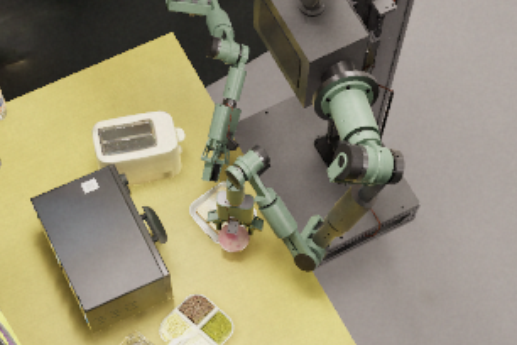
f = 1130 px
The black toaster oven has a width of 0.9 ft.
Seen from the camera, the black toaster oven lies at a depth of 9.6 ft.
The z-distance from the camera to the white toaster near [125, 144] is 10.1 ft.
